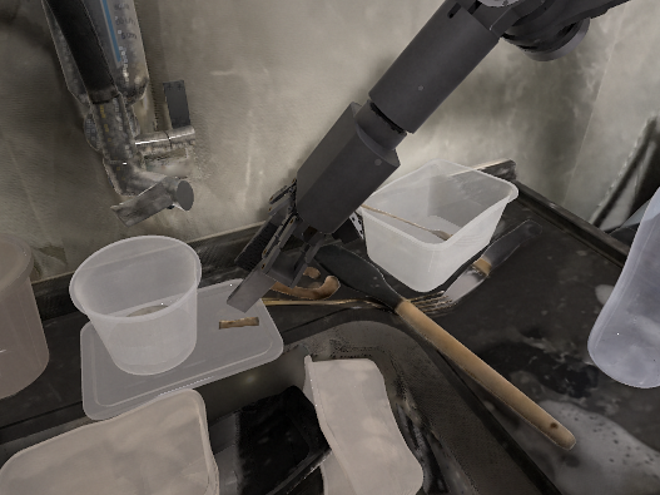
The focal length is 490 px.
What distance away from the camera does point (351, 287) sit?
54.3cm

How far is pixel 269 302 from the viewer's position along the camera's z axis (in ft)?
1.74

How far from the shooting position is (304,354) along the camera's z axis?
1.760 ft

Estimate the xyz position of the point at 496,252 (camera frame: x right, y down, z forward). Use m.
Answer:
(0.199, 0.005, 0.589)

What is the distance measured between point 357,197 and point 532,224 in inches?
14.08

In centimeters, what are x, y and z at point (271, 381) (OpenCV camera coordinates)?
(-6.4, 14.4, 53.2)

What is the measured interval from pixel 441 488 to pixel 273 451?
0.548ft

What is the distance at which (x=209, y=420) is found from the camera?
517 mm

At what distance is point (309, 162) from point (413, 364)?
254mm

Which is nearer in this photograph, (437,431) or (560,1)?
(560,1)

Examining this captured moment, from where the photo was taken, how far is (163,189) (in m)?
0.34

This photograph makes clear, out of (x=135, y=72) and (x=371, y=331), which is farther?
(x=371, y=331)

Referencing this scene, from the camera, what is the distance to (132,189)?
363mm

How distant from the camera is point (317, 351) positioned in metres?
0.54

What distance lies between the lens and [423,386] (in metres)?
0.53

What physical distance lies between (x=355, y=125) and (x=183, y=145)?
0.17 meters

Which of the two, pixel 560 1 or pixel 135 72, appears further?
pixel 135 72
